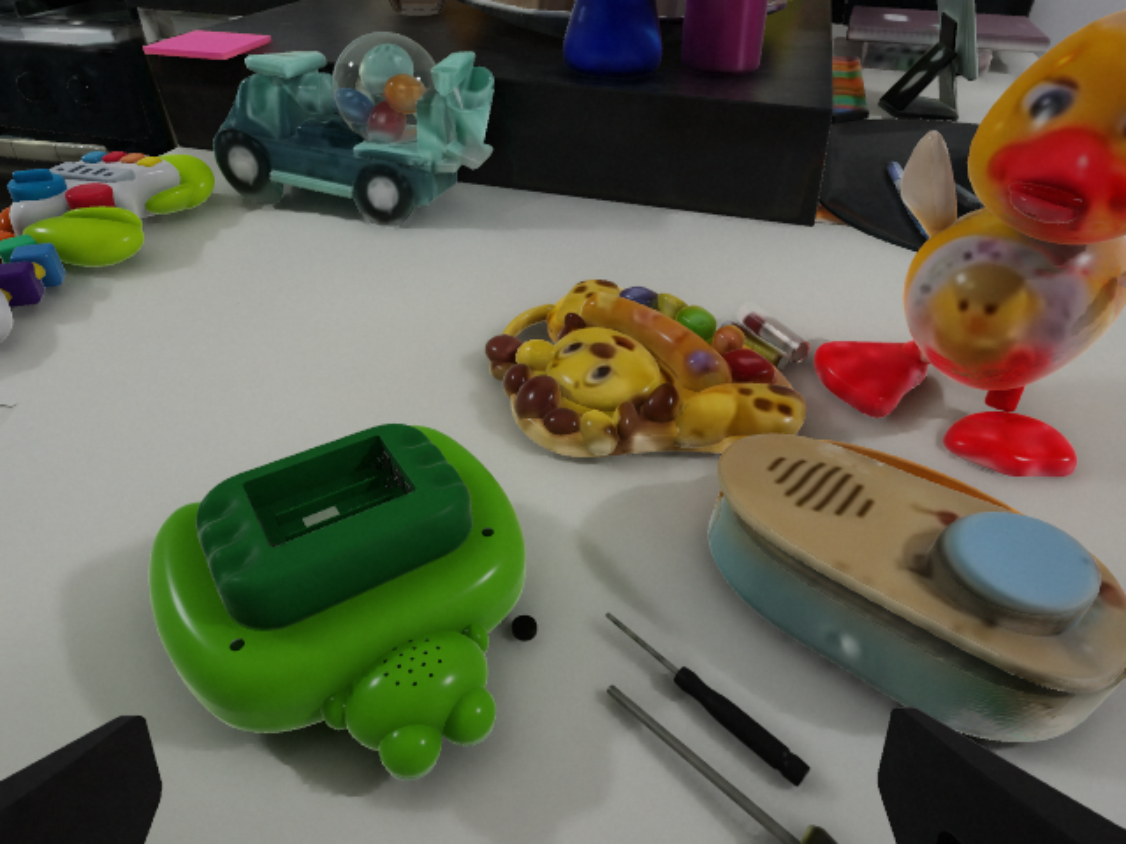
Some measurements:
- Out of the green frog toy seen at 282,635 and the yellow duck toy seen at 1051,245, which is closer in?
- The green frog toy.
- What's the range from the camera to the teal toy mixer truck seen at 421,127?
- 50.8 centimetres.
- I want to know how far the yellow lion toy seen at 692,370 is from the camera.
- 35.0 centimetres.
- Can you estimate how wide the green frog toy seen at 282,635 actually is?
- 11.7 centimetres.
